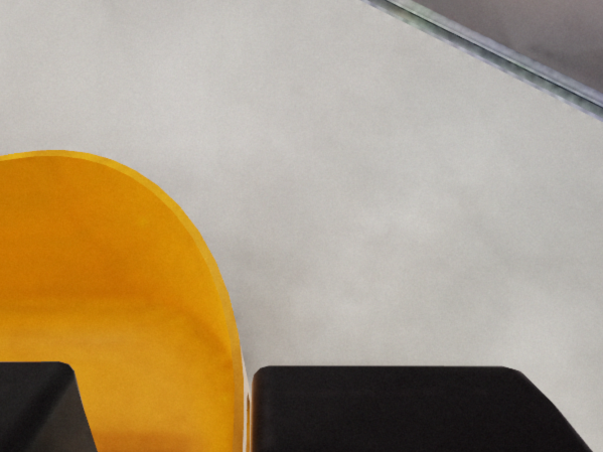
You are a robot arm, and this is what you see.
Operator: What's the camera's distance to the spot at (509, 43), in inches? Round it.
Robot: 16in
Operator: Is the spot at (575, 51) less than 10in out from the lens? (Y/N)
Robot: N
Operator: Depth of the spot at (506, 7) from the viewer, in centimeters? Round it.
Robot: 39cm
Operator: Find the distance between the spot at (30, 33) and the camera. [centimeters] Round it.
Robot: 34cm
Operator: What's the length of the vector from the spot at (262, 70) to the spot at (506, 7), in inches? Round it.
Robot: 8in
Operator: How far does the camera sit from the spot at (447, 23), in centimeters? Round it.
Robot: 37cm
